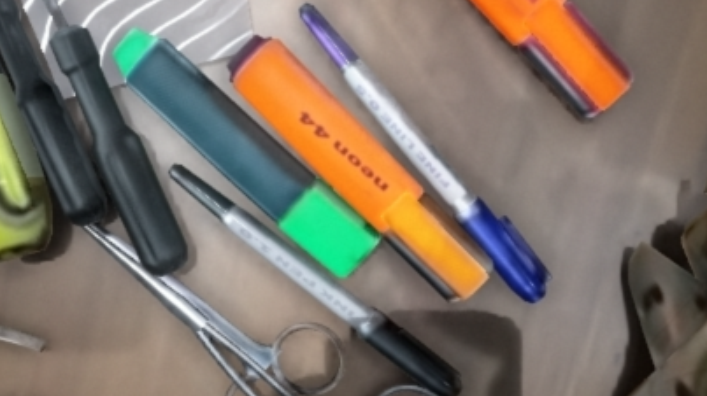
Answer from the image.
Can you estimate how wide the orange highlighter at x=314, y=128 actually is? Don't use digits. one inch
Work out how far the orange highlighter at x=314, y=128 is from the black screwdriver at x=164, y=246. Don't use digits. three inches
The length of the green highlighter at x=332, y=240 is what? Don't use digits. five inches
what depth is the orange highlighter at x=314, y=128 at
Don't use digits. ten inches
